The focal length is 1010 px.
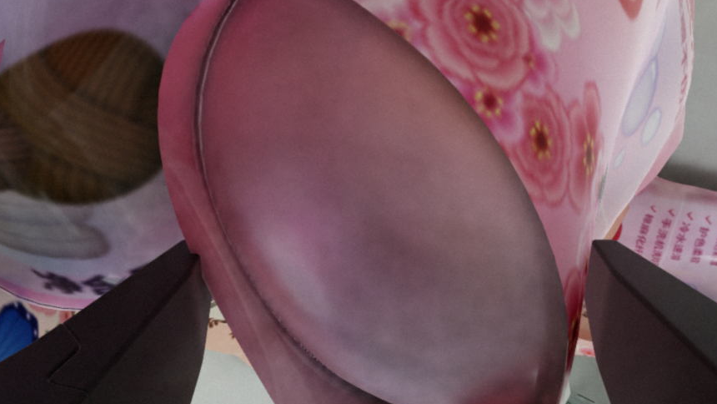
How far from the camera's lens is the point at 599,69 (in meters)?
0.133

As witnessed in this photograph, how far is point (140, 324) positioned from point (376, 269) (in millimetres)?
32

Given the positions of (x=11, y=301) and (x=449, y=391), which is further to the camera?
(x=11, y=301)

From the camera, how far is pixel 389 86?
124 mm

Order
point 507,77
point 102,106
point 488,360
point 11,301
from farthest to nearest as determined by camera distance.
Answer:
point 11,301 → point 102,106 → point 488,360 → point 507,77

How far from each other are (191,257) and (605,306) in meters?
0.062

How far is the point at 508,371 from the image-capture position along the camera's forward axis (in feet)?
0.455

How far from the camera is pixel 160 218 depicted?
19.2 cm

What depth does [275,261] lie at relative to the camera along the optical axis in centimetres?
14.8

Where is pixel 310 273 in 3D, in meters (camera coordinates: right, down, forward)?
(-0.007, 0.010, 0.144)

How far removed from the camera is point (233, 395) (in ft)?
1.266

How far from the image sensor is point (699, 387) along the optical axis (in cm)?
11.8

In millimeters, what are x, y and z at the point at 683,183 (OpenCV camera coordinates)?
(171, -10, 530)

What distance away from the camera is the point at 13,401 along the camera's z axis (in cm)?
10.7

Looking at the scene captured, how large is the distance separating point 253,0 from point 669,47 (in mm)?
120

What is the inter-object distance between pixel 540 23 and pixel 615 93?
1.03 inches

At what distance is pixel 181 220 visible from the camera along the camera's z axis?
5.89 inches

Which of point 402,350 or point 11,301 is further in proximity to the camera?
point 11,301

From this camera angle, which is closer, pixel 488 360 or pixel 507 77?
pixel 507 77

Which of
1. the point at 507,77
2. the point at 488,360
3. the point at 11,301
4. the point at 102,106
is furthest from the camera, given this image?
the point at 11,301

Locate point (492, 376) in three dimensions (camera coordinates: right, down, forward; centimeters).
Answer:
(1.9, 2.4, 14.0)

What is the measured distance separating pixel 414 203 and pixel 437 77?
1.6 centimetres
